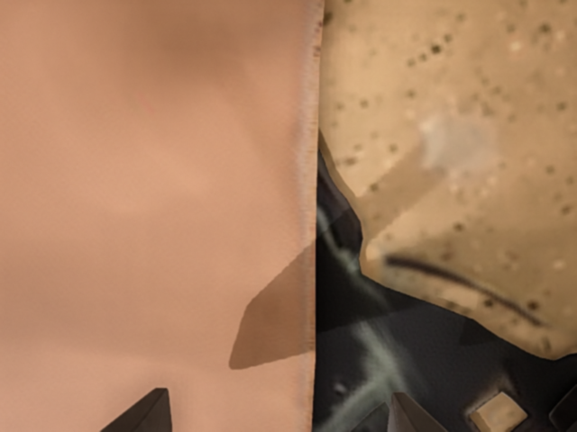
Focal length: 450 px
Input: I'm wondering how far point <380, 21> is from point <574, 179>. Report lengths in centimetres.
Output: roughly 6.5 cm
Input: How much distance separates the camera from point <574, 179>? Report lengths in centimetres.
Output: roughly 11.7 cm
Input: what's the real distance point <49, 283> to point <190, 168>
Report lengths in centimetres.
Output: roughly 4.7 cm
